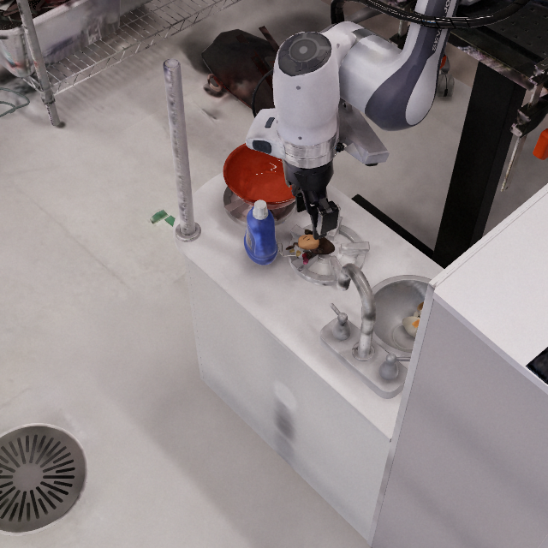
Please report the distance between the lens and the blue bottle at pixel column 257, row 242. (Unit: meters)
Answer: ~1.38 m
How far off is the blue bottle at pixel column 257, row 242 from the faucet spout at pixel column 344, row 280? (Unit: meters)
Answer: ~0.19 m
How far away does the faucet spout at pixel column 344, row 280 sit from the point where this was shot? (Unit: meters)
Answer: ~1.26 m
